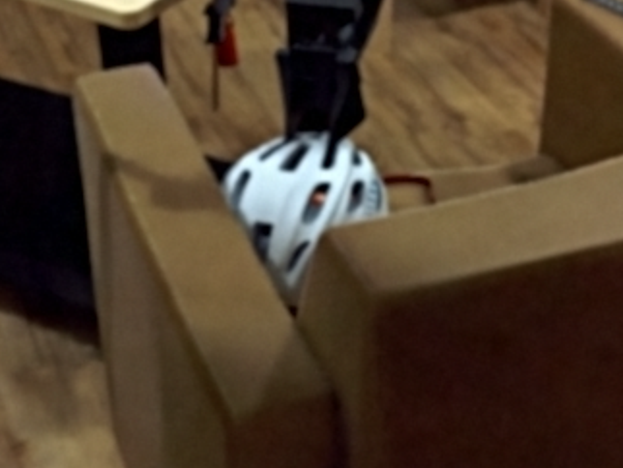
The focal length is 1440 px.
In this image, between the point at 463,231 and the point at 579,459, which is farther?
the point at 579,459

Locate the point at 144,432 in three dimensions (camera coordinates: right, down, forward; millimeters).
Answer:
(-202, 239, 1729)

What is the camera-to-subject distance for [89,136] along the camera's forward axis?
5.488 ft

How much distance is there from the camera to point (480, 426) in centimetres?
124.6

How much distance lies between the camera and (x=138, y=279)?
151.5 centimetres

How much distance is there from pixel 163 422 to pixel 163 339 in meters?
0.148

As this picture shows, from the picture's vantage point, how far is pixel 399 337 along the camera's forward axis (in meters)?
1.147

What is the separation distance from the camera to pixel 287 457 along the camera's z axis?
1.265m

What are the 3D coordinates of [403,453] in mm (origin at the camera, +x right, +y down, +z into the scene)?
(78, 187, 1233)

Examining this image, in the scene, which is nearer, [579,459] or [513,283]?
[513,283]

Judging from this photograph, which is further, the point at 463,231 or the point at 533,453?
the point at 533,453

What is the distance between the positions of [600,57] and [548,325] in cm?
72.6

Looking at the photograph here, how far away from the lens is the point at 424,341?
1.160 metres

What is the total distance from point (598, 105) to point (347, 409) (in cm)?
78.8

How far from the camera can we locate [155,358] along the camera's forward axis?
1.510 metres

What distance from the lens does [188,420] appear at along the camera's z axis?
1386 millimetres

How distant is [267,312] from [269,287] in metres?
0.040

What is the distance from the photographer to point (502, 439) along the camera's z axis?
1.268 meters

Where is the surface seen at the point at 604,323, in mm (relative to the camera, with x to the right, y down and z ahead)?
(247, 76, 1225)

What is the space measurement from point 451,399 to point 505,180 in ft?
2.609

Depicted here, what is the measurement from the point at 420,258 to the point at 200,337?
10.35 inches
